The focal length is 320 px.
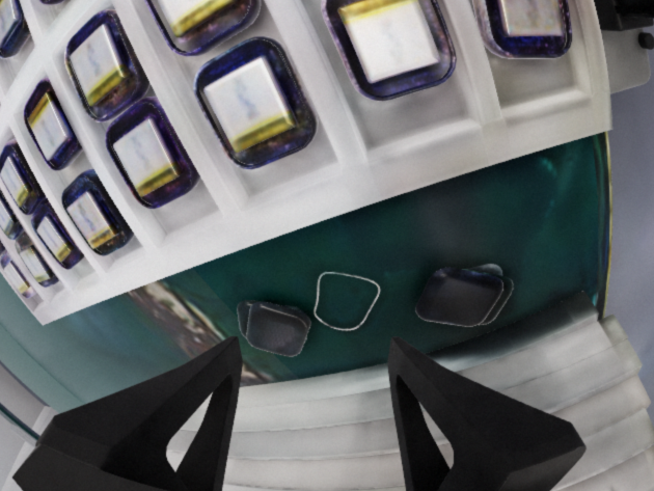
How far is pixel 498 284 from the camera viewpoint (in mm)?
152

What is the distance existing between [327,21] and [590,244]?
0.185 metres

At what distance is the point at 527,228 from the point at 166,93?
0.182 meters

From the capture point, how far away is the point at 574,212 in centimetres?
13.7

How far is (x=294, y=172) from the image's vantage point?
130 mm

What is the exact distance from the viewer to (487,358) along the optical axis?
0.174 meters

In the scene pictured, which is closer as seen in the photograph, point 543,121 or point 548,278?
point 543,121

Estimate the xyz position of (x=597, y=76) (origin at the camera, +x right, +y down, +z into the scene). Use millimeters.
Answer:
(108, -67, 81)

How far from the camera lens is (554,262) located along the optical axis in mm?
156

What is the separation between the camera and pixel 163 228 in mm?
151

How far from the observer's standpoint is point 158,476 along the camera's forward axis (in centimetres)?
4.7

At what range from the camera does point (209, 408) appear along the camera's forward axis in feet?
0.301

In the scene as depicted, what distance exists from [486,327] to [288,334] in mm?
130

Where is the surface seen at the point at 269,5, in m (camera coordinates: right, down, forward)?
(-0.019, -0.081, 0.084)

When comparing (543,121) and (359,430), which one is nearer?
(543,121)

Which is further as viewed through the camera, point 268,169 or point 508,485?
point 268,169

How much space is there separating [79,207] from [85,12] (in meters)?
0.099
